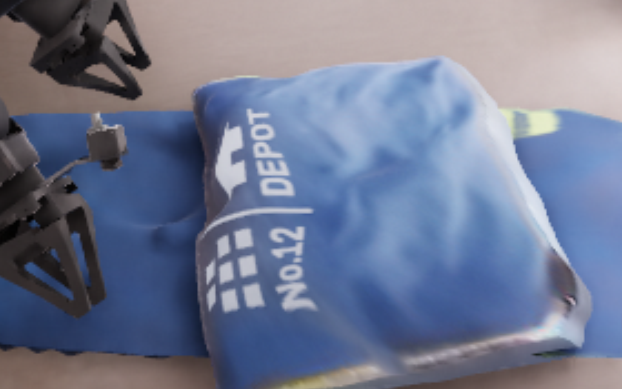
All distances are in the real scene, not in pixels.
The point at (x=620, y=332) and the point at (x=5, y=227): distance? 506 mm
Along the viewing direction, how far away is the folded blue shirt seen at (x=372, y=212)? 1048 mm
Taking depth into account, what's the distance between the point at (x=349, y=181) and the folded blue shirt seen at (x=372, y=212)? 46 mm
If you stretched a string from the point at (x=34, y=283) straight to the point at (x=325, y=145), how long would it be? 286 mm
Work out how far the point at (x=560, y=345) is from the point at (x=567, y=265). 73 mm
